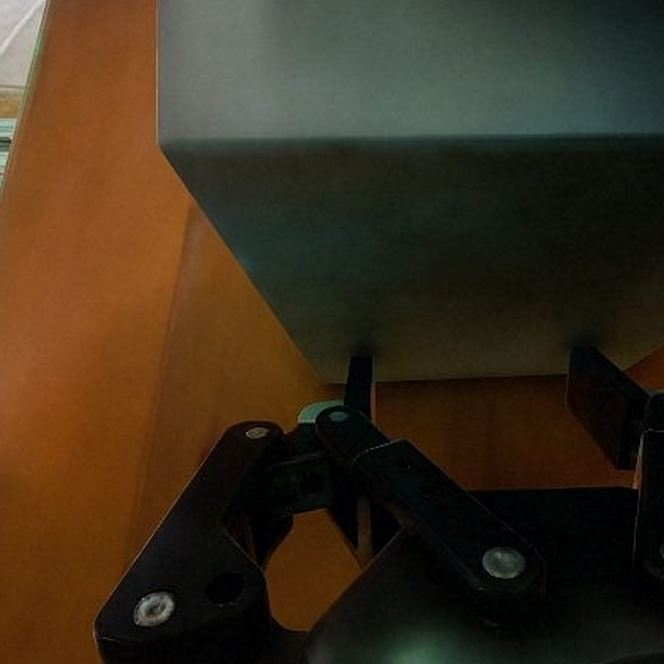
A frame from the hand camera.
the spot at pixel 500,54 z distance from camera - 7 cm
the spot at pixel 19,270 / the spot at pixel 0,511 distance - 10 cm
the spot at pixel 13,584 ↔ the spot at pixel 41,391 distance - 7 cm
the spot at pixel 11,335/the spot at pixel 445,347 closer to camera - the spot at pixel 445,347
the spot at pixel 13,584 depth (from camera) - 20 cm
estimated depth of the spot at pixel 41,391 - 21 cm
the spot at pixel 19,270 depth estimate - 22 cm
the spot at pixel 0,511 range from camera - 20 cm
